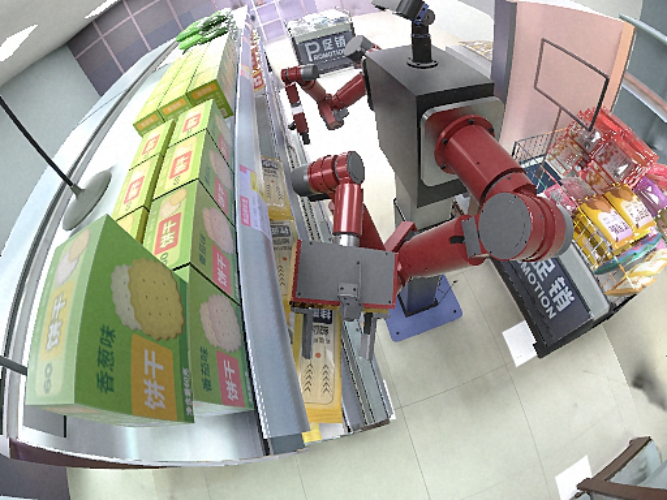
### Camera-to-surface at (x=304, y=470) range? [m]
I'd estimate 1.189 m.

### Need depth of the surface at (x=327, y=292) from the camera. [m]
Approximately 0.380 m.

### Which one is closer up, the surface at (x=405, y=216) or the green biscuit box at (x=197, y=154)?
The green biscuit box at (x=197, y=154), I think.

